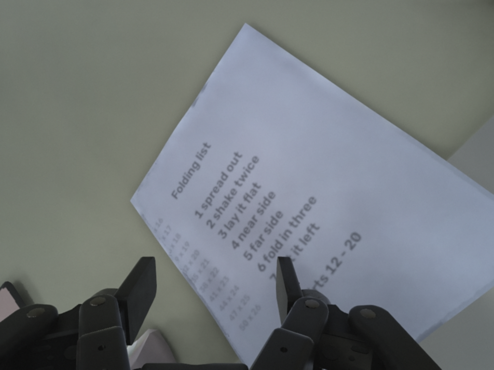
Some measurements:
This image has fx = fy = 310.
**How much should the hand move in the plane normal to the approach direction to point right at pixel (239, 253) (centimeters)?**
1.1 centimeters to the right / 1.4 centimeters down

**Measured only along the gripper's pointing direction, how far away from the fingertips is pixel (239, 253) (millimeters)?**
approximately 48 millimeters

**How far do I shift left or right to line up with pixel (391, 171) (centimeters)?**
10.1 centimeters to the right

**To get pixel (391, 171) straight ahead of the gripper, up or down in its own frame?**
up

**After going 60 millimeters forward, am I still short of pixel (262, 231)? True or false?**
false

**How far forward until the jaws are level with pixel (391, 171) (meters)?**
approximately 0.032 meters

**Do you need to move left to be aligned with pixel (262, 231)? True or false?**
false

